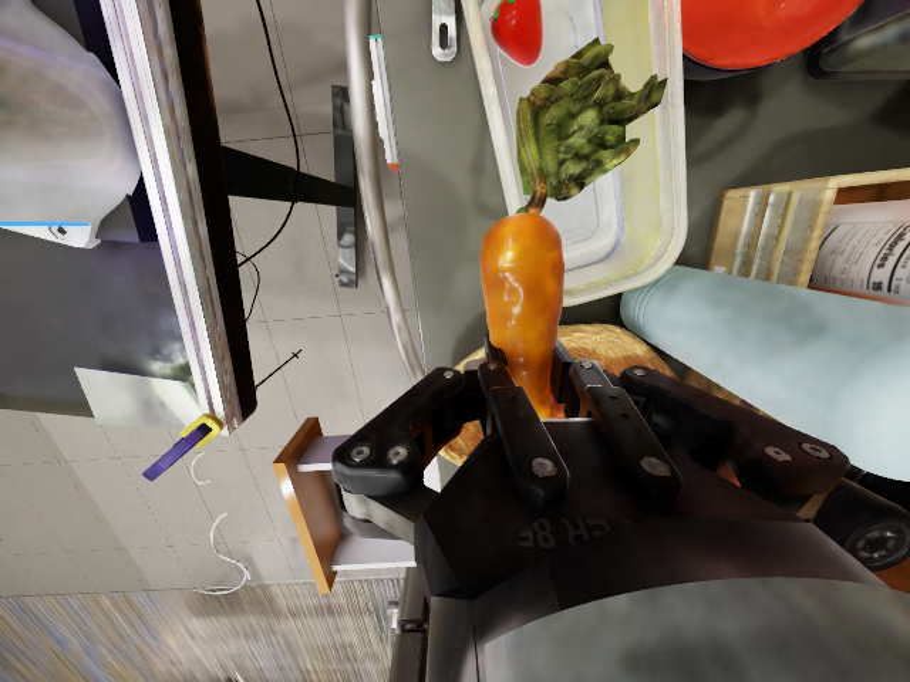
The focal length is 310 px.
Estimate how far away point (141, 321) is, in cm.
32.2
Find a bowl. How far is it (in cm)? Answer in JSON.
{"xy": [688, 70], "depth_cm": 21.2}
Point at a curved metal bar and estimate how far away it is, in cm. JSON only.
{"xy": [361, 9], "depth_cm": 28.5}
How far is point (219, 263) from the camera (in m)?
0.30
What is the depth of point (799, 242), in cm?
20.9
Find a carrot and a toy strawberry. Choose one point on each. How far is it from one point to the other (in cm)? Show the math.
Carrot: at (583, 98), depth ≈ 13.8 cm
Toy strawberry: at (516, 37), depth ≈ 20.9 cm
Offset across the image ≈ 10.0 cm
Depth offset = 20.9 − 13.8 = 7.1 cm
Distance = √(offset across the image² + depth offset²) = √(10.0² + 7.1²) = 12.3 cm
